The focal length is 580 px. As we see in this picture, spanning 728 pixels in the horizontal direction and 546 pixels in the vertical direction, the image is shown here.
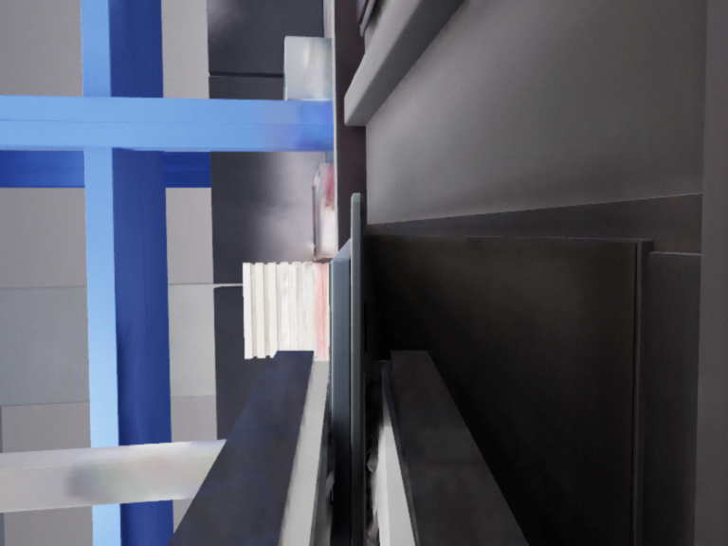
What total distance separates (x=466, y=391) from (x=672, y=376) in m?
0.072

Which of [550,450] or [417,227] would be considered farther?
[417,227]

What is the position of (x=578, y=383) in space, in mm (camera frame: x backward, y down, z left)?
(-84, 16, -31)

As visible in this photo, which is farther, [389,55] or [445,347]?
[389,55]

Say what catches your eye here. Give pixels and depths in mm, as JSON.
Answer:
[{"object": "panel", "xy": [345, 532], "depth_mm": 56}]

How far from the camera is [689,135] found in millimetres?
65

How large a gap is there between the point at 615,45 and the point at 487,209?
5.3 cm

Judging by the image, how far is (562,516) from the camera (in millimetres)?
90

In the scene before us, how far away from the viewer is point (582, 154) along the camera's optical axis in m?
0.088

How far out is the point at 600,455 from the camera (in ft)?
0.258

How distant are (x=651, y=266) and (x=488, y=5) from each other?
0.264 ft

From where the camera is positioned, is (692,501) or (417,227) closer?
(692,501)

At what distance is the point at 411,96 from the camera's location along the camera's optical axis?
0.646 ft

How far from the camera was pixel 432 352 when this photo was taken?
0.164 m

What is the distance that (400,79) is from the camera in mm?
209

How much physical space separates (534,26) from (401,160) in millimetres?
113

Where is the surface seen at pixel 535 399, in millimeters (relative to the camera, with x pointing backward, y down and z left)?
(-99, 21, -29)

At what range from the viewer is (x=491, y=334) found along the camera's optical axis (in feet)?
0.388
